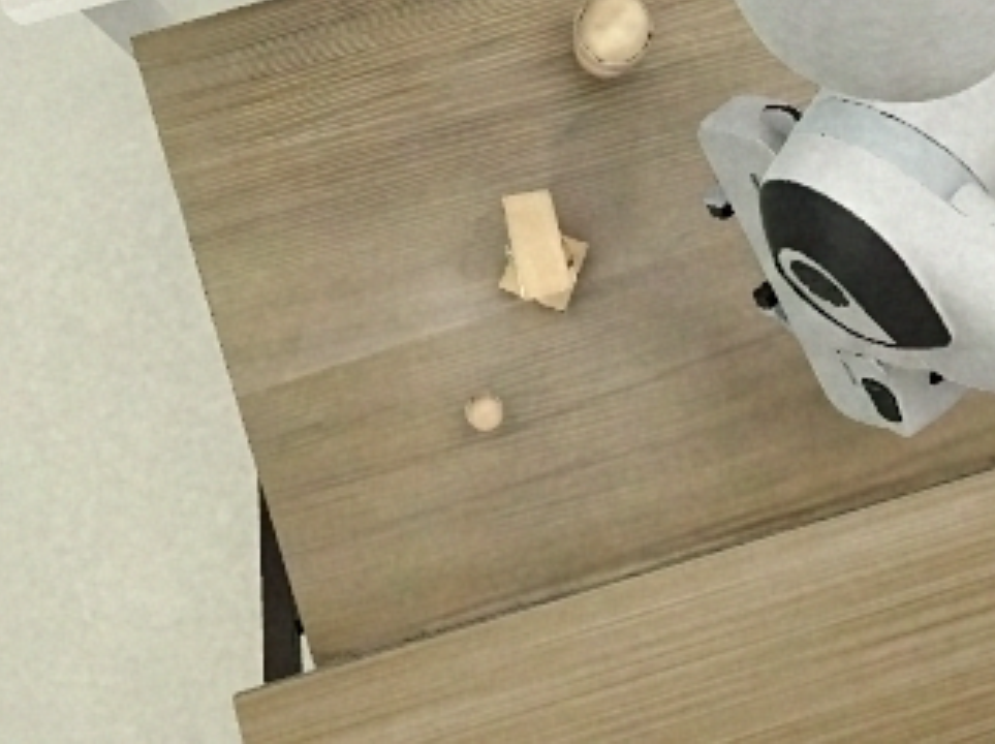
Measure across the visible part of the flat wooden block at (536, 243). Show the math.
Real size ≈ 6.1 cm
Opposite edges: (525, 192), (547, 294)
Apparent size = √((547 - 525)² + (294 - 192)²) = 104 px
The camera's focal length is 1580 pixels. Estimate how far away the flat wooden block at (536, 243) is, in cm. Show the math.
Distance from the camera = focal length · real size / apparent size = 1580 · 6.1 / 104 = 92.7 cm
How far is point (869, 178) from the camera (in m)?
0.671
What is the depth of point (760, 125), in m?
0.827
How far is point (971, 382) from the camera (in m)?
0.738
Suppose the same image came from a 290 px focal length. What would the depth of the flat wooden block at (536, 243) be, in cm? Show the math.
Distance from the camera = focal length · real size / apparent size = 290 · 6.1 / 104 = 17.0 cm
